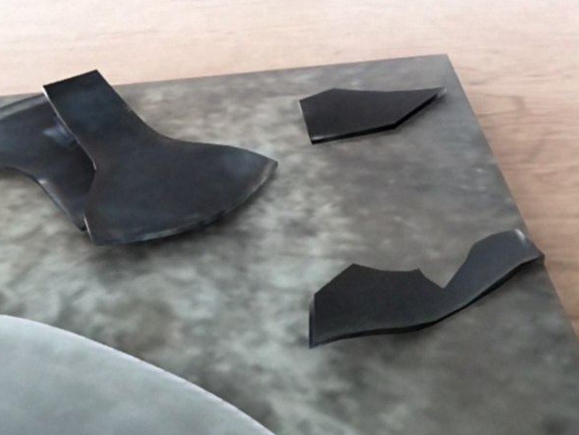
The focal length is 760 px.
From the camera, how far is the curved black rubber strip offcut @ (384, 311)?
16.6 cm
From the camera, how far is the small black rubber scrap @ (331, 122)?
23.9 cm
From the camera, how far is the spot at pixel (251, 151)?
22.7 cm
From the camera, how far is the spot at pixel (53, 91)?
24.4 cm
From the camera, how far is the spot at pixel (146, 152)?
22.9 cm
